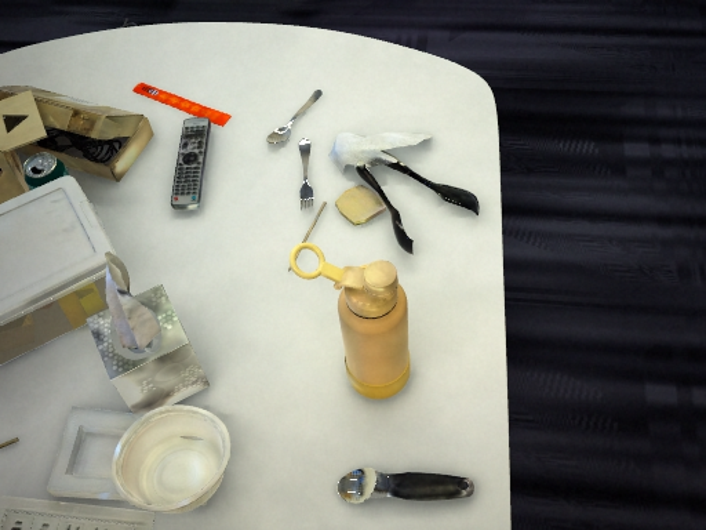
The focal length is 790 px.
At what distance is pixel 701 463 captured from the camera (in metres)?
1.798

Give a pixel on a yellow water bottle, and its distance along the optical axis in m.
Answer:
[382, 305], 0.949 m

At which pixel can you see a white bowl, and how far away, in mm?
(155, 465), 1065 mm

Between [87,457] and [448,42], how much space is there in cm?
201.6

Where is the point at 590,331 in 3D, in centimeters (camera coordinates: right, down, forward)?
(60.6, 17.0, 201.1)

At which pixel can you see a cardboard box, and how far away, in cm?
(84, 113), 132.8 cm

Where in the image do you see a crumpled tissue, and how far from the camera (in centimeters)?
(345, 145), 136.8 centimeters

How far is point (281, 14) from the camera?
2836 millimetres

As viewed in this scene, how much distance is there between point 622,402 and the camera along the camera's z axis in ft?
6.218

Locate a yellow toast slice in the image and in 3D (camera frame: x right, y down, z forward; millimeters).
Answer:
(361,198), at (15, -112, 1328)

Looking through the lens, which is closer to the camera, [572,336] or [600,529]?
[600,529]

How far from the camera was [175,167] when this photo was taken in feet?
4.543

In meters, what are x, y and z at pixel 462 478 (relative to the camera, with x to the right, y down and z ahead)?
(0.143, 0.279, 1.033)

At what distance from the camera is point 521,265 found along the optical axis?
2.142 metres

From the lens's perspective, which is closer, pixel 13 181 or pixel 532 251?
pixel 13 181

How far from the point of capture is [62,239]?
1176 millimetres

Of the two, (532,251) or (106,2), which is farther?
(106,2)

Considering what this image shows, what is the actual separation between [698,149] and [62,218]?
6.133ft

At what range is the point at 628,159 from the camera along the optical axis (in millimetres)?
2331

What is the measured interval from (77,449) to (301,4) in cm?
213.8

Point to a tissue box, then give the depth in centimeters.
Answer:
(127, 327), 104.0 centimeters

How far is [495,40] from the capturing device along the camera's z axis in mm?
2674

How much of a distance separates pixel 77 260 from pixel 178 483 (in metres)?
0.358
